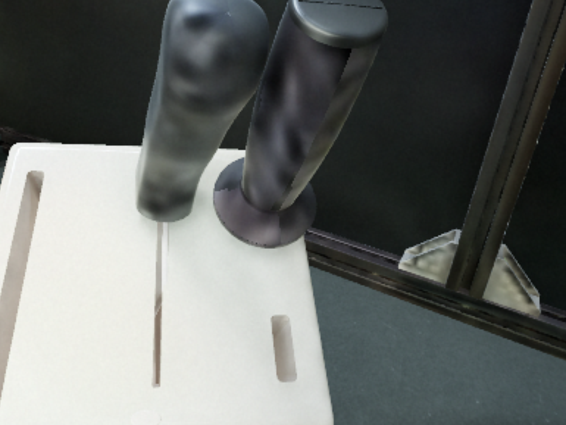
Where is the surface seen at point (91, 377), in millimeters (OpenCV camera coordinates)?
(-35, 30, 83)

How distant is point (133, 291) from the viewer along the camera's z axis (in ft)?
0.302

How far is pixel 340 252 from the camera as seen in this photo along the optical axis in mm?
315

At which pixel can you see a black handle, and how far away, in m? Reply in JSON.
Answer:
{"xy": [302, 115], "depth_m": 0.072}

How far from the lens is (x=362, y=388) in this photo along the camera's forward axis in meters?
0.238

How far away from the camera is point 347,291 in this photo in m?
0.308

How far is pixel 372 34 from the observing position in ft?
0.204

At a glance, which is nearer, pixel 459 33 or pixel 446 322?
pixel 459 33

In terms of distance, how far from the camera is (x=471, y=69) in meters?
0.268

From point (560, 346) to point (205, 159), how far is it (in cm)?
27.2

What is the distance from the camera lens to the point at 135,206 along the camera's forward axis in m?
0.098

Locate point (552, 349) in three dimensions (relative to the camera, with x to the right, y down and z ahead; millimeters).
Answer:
(144, 73, 283)

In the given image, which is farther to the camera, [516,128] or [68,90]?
[68,90]

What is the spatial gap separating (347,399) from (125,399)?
0.168 metres

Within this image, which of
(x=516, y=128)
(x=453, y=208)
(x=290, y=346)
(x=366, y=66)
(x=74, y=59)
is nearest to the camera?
(x=366, y=66)

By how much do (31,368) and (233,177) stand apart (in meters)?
0.055

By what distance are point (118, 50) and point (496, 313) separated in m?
0.326

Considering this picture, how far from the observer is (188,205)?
0.100 m
